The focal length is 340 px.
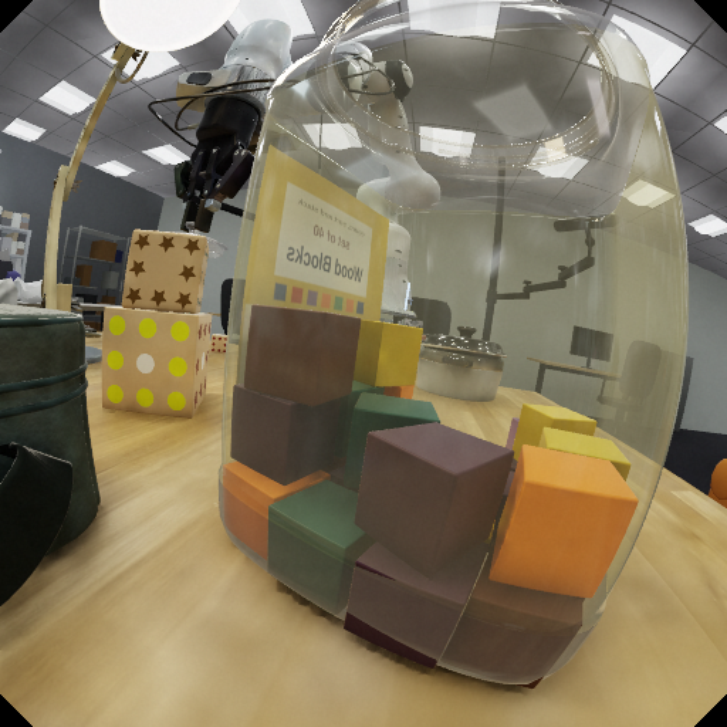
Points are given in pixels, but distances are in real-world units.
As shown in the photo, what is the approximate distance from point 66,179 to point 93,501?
471mm

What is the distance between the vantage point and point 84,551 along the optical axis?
0.224 feet

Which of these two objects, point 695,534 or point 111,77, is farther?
point 111,77

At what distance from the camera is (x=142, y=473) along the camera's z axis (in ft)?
0.41

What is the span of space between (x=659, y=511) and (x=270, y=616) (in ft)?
0.69

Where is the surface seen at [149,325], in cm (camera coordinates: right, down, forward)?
(-14.0, -2.5, 19.0)

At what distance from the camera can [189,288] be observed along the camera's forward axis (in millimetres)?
201

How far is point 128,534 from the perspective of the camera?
0.09 metres

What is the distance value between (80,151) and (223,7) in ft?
0.84

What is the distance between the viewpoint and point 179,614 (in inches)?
2.43

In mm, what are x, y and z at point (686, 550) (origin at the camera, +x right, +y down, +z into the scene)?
(156, 90, 91)

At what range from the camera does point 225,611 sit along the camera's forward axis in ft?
0.22

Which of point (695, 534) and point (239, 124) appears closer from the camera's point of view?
point (695, 534)

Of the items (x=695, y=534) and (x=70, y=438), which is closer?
(x=70, y=438)

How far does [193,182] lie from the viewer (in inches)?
13.38

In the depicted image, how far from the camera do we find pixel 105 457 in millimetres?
128

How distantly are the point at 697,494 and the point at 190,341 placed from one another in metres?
0.38

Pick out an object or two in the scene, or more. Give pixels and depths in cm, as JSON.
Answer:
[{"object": "puzzle cube", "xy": [161, 267], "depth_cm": 19.1}, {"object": "desk lamp", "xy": [199, 17], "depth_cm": 21.4}, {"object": "pale wood cube", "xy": [161, 376], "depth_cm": 19.8}, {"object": "clear jar", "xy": [524, 171], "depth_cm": 4.5}, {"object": "plum block", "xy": [367, 629], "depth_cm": 6.3}]
